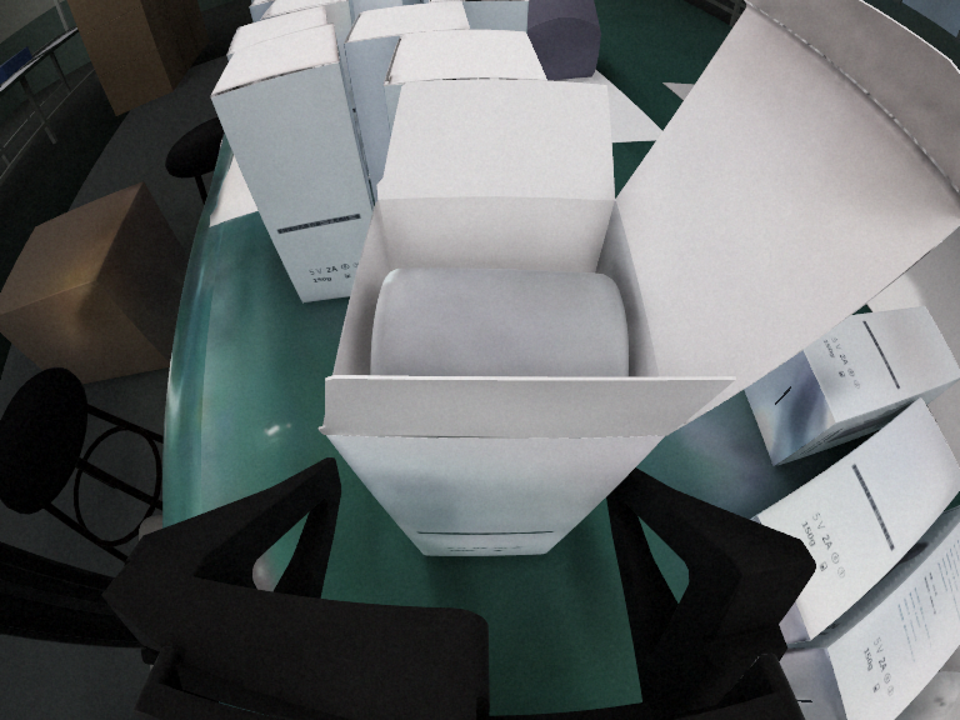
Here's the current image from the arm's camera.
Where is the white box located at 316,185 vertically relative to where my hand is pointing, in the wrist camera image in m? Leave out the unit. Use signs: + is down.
-0.086

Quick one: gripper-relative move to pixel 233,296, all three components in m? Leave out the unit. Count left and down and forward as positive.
0.200, -0.002, 0.210

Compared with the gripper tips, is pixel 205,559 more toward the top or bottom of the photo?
bottom

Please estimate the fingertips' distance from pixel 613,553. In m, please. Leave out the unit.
0.139

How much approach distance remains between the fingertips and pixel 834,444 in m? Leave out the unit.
0.089

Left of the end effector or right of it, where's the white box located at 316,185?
left

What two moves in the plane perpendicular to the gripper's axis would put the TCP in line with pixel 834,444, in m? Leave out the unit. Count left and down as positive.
-0.254, 0.065

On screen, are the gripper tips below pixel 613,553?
no

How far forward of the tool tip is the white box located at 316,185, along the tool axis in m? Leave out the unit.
0.147

